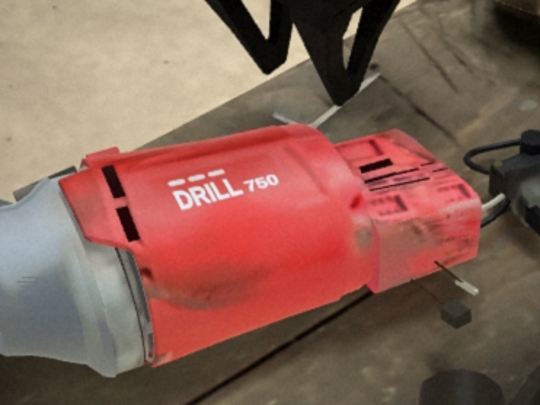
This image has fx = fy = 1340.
> I need to know if pixel <246, 211> is closer than 110 centimeters to the camera.
yes
> Can you tell how far the red drill motor housing near <253, 195> is from the camera?
51.2 centimeters
> Checking: how far is pixel <53, 255> from my camera right now?
49.8 centimeters
